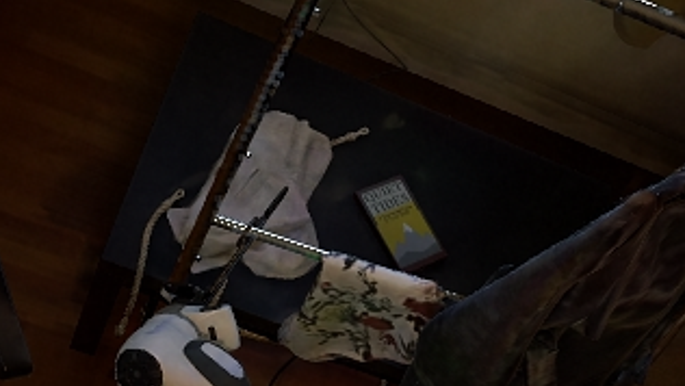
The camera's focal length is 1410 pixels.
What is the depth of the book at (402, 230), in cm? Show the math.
Physical size ~ 18.7 cm
Edges: (376, 184), (424, 268)
Size in pixels = sqrt((424 - 376)**2 + (268 - 184)**2) = 97 px
Depth = focal length * physical size / size in pixels = 1410 * 18.7 / 97 = 271.8 cm
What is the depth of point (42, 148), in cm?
294.2
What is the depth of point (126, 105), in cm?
305.3
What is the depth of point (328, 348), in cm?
238.0
